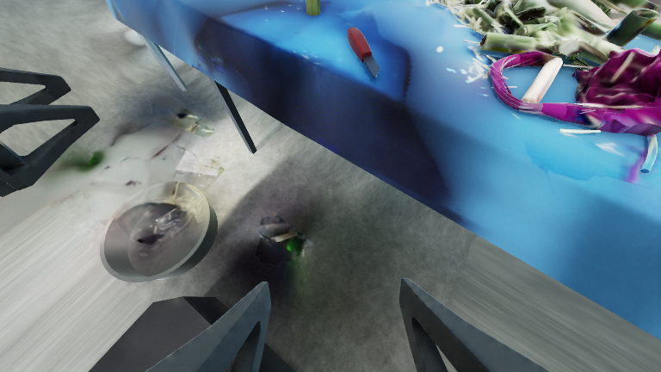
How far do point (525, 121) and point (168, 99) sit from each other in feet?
5.777

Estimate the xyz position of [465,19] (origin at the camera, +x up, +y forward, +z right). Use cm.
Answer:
(30.2, 39.5, 24.4)

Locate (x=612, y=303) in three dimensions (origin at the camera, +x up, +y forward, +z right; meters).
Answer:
(-0.152, 0.282, 0.365)

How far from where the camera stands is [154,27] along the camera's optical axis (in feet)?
1.741

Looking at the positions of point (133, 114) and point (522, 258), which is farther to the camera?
point (133, 114)

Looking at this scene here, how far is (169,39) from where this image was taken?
521mm

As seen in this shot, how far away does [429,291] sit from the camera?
34.43 inches

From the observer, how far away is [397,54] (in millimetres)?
349

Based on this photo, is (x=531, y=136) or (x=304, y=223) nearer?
(x=531, y=136)

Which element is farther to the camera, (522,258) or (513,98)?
(522,258)

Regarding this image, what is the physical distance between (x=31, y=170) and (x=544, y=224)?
1.739 feet

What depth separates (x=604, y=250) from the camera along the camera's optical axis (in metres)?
0.257

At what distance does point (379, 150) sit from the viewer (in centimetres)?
35.3

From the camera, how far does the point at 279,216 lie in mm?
1023

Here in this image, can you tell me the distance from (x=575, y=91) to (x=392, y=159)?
26.6 cm

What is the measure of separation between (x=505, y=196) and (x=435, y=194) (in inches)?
3.32

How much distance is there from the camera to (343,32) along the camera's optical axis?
0.379 m
